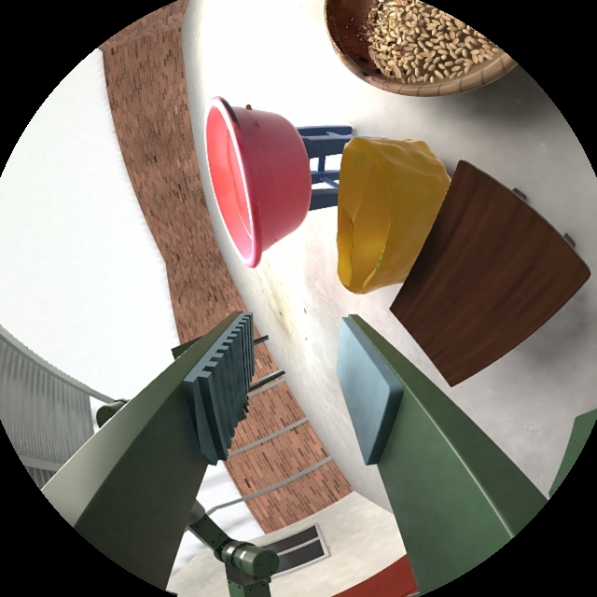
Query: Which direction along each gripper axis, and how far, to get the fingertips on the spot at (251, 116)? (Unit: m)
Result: left by 0.076; up by 0.281; forward by 0.265
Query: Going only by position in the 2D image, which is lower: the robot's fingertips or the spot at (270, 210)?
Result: the robot's fingertips
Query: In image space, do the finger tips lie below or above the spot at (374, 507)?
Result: above
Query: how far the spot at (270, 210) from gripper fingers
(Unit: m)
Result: 0.318
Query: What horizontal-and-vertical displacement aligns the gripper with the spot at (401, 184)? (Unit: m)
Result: right by 0.151; up by 0.139
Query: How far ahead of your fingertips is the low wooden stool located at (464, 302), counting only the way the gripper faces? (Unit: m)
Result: 0.193
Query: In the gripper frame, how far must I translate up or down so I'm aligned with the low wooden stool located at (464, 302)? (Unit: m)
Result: down by 0.030
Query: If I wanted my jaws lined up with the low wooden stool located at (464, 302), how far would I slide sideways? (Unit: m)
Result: right by 0.261
